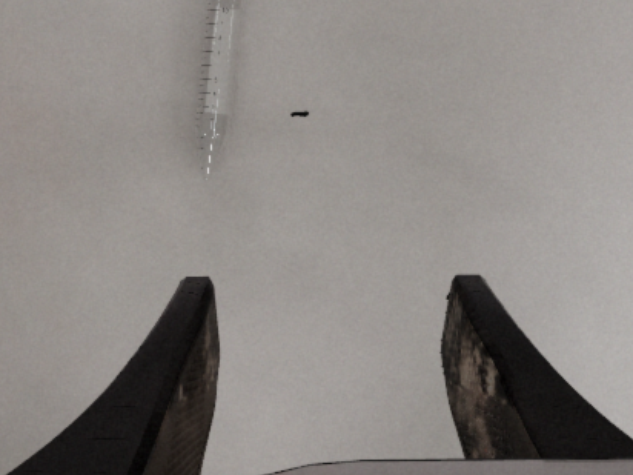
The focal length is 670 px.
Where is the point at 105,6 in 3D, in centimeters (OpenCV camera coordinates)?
(-10.4, -11.3, 32.5)

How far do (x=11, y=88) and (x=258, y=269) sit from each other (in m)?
0.155

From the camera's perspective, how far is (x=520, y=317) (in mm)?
320

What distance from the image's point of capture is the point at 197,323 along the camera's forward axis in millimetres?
124

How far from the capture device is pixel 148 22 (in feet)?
1.063

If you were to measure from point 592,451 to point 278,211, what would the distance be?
244mm

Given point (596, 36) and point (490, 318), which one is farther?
point (596, 36)

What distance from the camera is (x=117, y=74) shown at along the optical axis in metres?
0.328

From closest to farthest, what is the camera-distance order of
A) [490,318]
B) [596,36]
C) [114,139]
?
[490,318], [596,36], [114,139]

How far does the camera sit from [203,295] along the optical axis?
132 mm

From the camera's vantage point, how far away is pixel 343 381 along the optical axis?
1.087ft

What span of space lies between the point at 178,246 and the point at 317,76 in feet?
0.355

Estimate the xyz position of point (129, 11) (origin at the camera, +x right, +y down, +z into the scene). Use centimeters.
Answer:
(-9.1, -11.0, 32.4)

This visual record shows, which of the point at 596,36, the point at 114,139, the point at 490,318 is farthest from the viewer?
the point at 114,139

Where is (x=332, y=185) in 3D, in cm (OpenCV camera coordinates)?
(0.8, -2.5, 32.3)

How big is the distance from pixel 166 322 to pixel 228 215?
8.21 inches

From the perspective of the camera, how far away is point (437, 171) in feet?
1.041

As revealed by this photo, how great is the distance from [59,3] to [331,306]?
0.659ft

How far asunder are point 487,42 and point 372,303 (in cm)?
13.5

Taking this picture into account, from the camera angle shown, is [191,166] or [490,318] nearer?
[490,318]

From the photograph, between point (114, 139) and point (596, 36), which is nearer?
point (596, 36)

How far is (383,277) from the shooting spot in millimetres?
324

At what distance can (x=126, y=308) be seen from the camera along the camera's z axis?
338 mm
